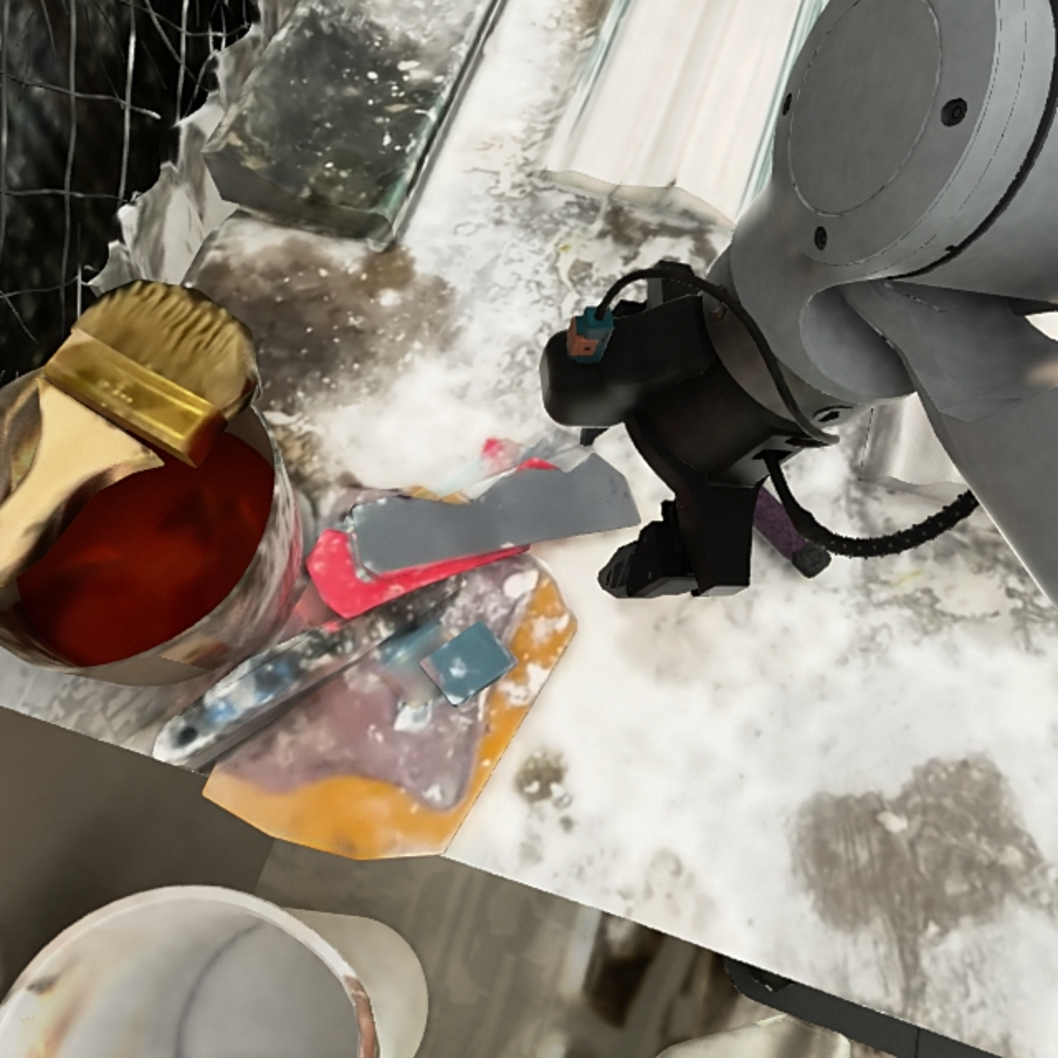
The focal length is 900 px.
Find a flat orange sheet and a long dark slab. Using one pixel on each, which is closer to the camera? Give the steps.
Flat orange sheet: at (386, 748), depth ≈ 45.5 cm
Long dark slab: at (329, 100), depth ≈ 60.8 cm
Compare the depths: 45.5 < 60.8
Answer: flat orange sheet
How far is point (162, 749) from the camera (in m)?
0.439
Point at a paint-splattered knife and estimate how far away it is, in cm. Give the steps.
Pixel: (220, 726)
Edges: (289, 639), (321, 687)
Apparent size = √((321 − 289)² + (687 − 639)²) = 58 px
Actual size ≈ 3.0 cm
Distance = focal length × actual size ÷ apparent size = 900 × 3.0 ÷ 58 = 46.6 cm
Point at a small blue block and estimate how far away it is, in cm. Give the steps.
Pixel: (450, 668)
Edges: (436, 686), (501, 641)
Apparent size = √((501 − 436)² + (686 − 641)²) = 79 px
Actual size ≈ 4.1 cm
Distance = focal length × actual size ÷ apparent size = 900 × 4.1 ÷ 79 = 46.7 cm
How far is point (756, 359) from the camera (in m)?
0.287
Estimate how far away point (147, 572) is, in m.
0.481
